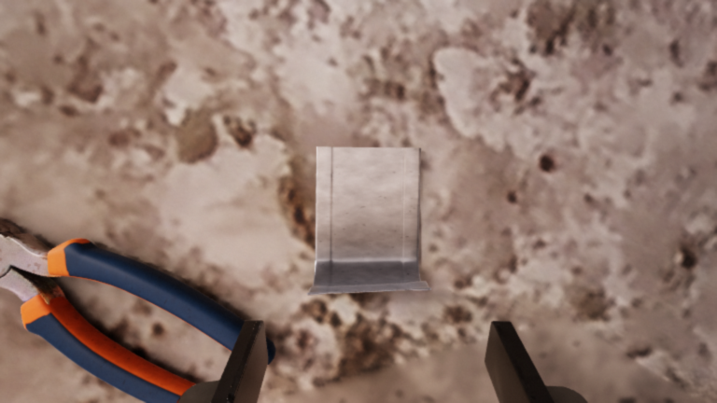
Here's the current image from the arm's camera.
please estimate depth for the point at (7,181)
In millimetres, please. 201mm
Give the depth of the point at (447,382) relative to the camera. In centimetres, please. 20.3cm
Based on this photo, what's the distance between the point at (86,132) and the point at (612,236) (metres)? 0.282m
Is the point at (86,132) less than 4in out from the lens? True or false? false
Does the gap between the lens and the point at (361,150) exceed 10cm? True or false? true
